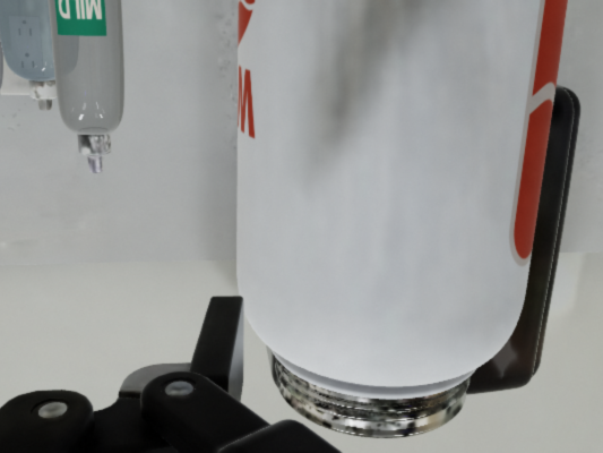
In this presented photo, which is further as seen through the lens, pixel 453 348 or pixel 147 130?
pixel 147 130

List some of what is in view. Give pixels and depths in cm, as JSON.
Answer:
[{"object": "clear soap bottle", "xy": [82, 26], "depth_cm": 56.9}]

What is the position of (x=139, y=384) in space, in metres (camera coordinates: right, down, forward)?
(-0.028, 0.027, 0.125)

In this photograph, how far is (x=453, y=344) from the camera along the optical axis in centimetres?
19.3

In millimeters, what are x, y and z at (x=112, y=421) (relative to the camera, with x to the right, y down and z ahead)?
(-30, 31, 114)

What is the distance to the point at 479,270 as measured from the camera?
188 mm

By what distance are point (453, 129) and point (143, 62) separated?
2.477 ft

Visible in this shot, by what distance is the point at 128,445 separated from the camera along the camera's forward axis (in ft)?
0.36

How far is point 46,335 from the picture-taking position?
0.97 metres

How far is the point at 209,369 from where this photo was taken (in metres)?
0.13

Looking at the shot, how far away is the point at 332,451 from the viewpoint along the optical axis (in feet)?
0.30

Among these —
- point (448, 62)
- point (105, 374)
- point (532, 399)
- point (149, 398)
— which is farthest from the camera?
point (532, 399)

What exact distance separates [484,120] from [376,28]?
0.113ft

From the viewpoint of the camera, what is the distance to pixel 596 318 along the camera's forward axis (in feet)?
3.59

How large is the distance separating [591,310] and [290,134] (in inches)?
40.02

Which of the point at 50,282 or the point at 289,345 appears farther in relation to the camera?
the point at 50,282

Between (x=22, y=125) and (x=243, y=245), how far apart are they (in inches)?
29.44

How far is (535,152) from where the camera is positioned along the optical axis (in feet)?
0.62
